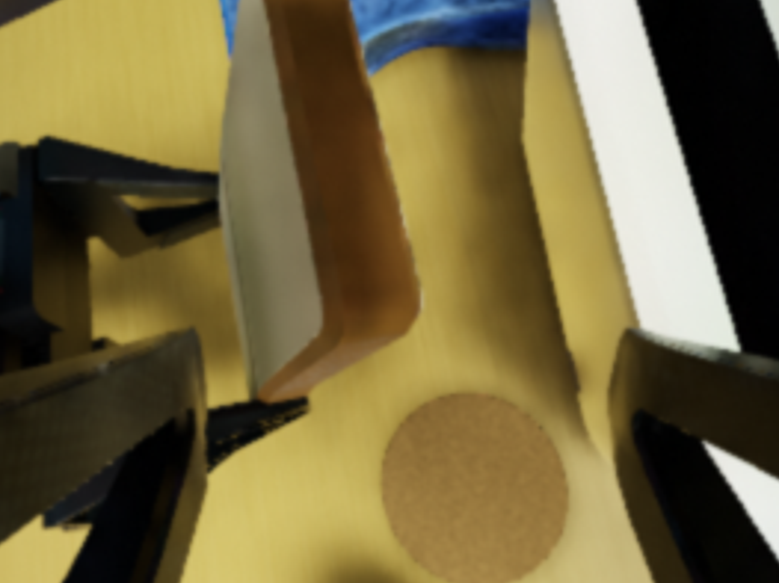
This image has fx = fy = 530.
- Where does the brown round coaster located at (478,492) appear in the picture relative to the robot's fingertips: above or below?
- Below
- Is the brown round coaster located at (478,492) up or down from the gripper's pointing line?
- Down
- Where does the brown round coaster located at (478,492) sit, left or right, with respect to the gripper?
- Right
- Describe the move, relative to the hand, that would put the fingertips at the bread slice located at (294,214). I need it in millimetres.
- Left by 20mm / up by 12mm / forward by 37mm
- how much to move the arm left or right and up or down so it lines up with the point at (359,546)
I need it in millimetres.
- Left by 7mm / down by 225mm
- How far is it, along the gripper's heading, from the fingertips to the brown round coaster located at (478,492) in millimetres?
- 156mm
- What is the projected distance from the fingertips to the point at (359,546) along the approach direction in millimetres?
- 158mm
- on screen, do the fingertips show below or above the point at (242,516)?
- Above
